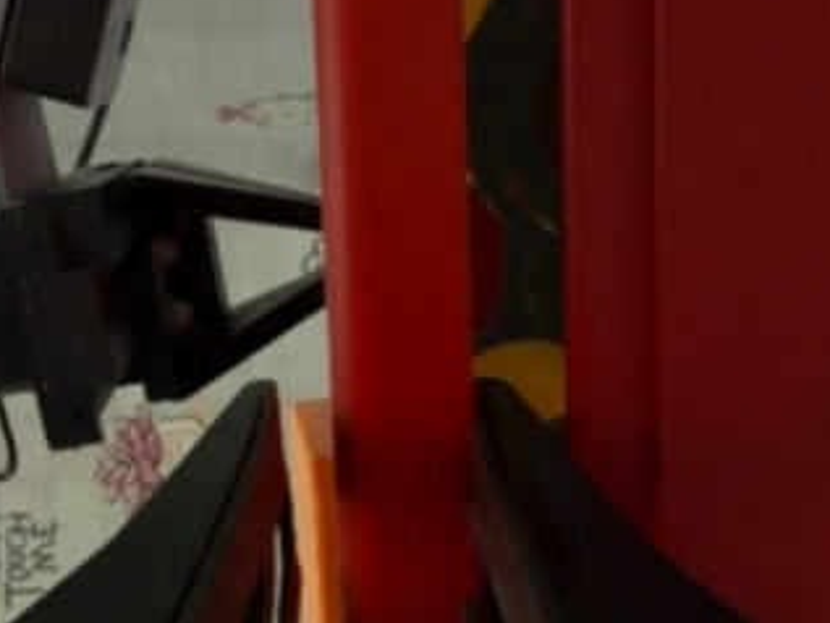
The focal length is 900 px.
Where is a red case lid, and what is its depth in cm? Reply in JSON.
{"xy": [422, 291], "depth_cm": 8.3}
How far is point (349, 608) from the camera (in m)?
0.089
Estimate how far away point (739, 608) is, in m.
0.092
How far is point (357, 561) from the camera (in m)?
0.087
